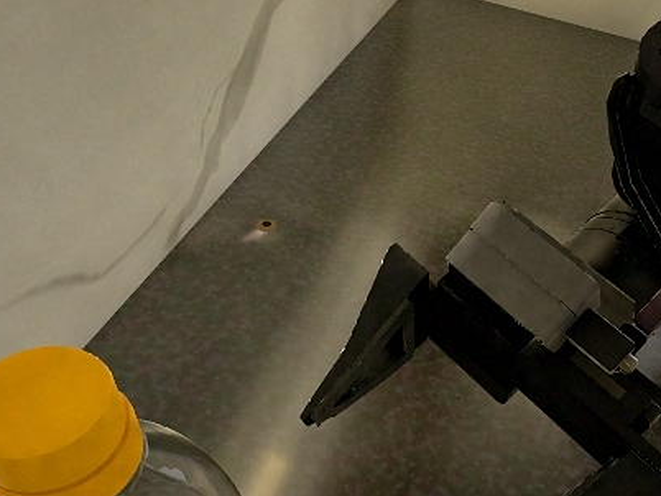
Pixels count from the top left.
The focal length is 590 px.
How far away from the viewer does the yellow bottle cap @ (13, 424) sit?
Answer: About 120 mm
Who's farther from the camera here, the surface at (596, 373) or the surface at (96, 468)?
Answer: The surface at (596, 373)
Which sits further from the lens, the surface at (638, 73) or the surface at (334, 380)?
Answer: The surface at (334, 380)
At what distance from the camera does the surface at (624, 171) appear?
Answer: About 217 mm
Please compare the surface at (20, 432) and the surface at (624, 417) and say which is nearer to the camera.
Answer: The surface at (20, 432)
